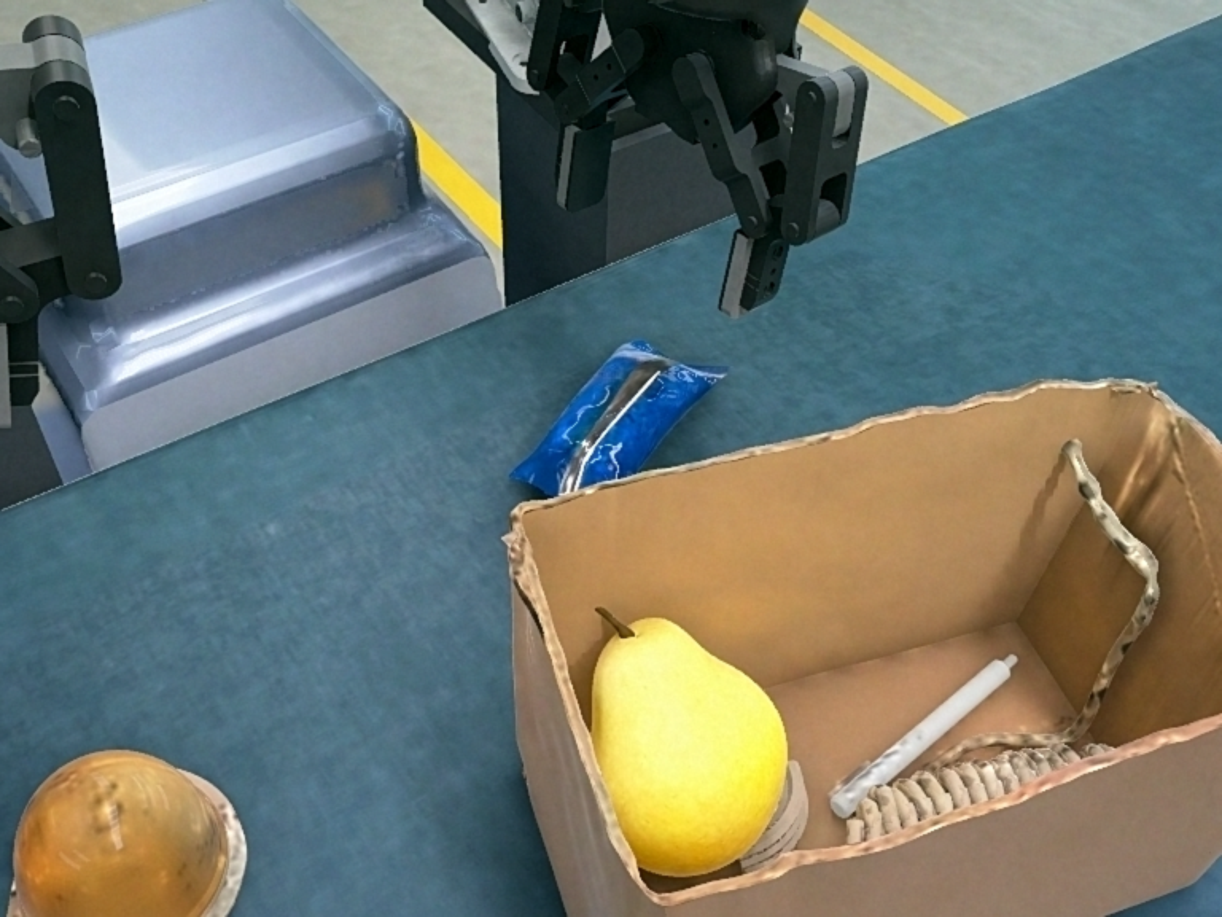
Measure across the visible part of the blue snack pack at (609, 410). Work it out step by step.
Real size ~ 4.6 cm
Endpoints: (583, 386), (652, 450)
Size in pixels = sqrt((652 - 583)**2 + (450 - 386)**2) = 94 px
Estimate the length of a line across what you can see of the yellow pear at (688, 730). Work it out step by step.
Real size ~ 8.3 cm
Endpoints: (684, 877), (692, 638)
Size in pixels = sqrt((692 - 684)**2 + (877 - 638)**2) = 239 px
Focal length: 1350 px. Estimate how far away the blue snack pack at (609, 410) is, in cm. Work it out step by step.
Depth = focal length * real size / size in pixels = 1350 * 4.6 / 94 = 66.1 cm
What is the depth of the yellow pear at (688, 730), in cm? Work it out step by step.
Depth = focal length * real size / size in pixels = 1350 * 8.3 / 239 = 46.9 cm
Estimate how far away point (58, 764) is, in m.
0.53
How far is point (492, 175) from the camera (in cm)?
204.6
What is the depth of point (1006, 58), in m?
2.31
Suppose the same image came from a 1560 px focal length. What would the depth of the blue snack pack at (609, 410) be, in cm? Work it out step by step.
Depth = focal length * real size / size in pixels = 1560 * 4.6 / 94 = 76.3 cm
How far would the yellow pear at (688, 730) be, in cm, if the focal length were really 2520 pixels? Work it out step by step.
Depth = focal length * real size / size in pixels = 2520 * 8.3 / 239 = 87.5 cm
